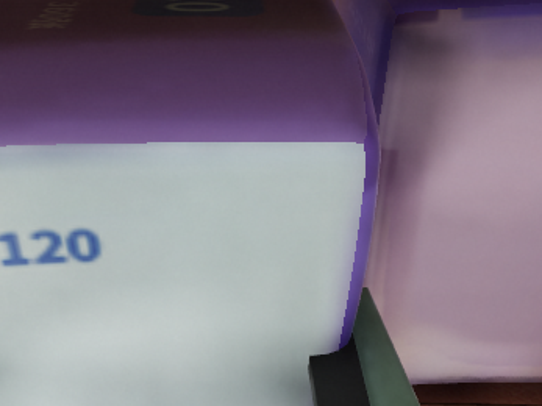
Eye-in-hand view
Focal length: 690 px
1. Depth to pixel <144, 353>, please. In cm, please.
10.4 centimeters.
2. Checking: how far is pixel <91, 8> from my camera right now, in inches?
4.8 inches.
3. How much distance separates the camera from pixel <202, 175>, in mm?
88 millimeters.
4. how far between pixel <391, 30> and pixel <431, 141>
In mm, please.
25 millimeters.
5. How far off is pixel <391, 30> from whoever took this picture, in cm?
13.7 centimeters.
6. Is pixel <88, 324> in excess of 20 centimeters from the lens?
Nope.
